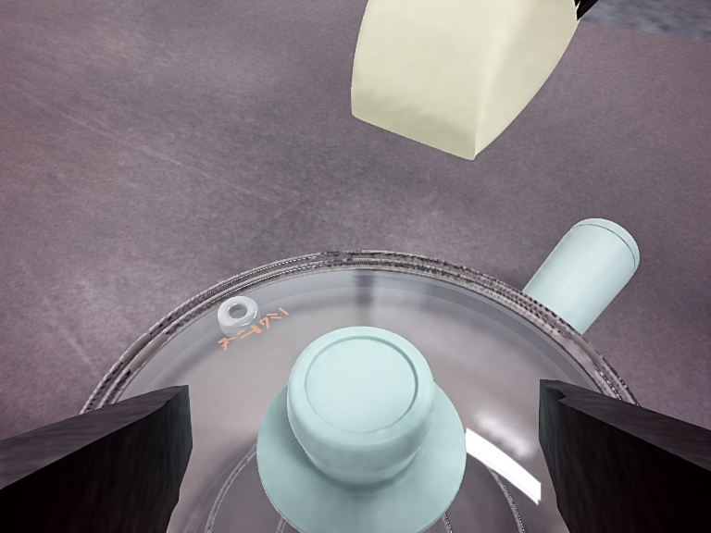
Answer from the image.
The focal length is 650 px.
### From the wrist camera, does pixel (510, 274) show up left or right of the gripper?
right

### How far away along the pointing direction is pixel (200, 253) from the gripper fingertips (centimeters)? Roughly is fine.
25

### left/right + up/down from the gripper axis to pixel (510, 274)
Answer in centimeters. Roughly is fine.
right: 8 / down: 3

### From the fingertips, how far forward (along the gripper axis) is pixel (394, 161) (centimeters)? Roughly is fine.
31

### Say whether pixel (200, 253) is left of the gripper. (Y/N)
Y

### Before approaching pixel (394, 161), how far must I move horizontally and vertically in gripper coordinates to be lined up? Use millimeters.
right: 23 / up: 24

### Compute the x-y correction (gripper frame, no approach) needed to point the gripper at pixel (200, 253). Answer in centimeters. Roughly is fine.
left: 8 / down: 2

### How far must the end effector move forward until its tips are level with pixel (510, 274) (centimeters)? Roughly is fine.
24

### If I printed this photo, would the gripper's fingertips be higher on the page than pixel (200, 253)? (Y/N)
N

